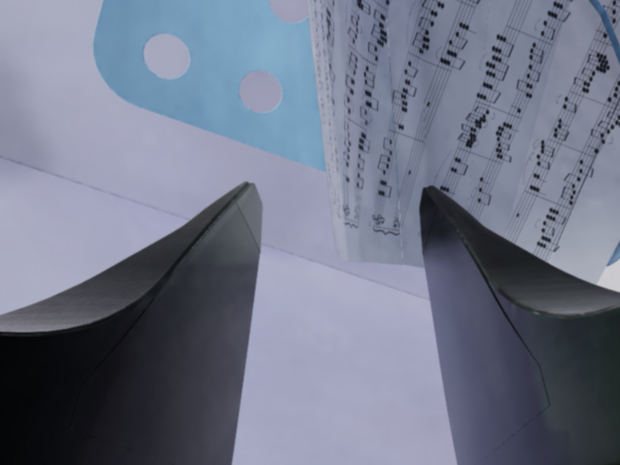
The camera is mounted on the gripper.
Can you tell me whether the surface at (30, 214) or the surface at (331, 272) is closer to the camera? The surface at (30, 214).
Give the depth of the surface at (419, 276) relative to the camera. 93.7 cm.
i need the depth for the surface at (11, 144) 82.0 cm.
Estimate the camera's range to the surface at (523, 219). 28.7 cm.
